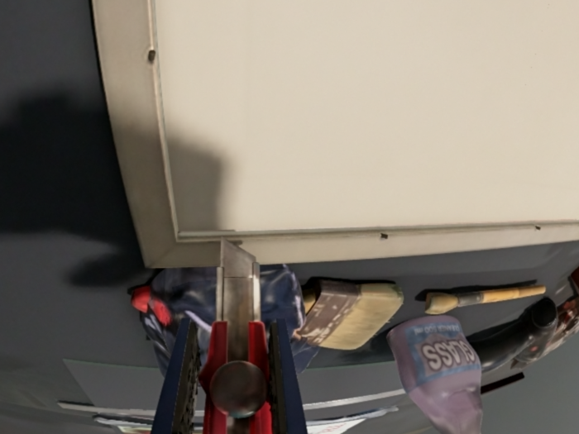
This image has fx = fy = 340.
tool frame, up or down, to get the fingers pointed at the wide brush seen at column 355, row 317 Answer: down
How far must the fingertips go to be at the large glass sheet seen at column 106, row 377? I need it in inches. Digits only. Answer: 10.3
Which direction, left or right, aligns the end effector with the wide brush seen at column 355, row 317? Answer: right
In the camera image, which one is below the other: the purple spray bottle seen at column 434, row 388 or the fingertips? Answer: the purple spray bottle seen at column 434, row 388
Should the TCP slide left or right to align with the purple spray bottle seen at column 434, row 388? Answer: right
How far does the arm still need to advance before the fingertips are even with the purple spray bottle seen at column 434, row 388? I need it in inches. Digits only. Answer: 2.0
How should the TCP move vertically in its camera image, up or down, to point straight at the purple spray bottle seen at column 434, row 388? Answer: down
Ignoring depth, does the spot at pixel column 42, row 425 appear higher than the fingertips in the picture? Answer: no
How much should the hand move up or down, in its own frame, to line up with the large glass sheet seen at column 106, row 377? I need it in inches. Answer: down: 7.4
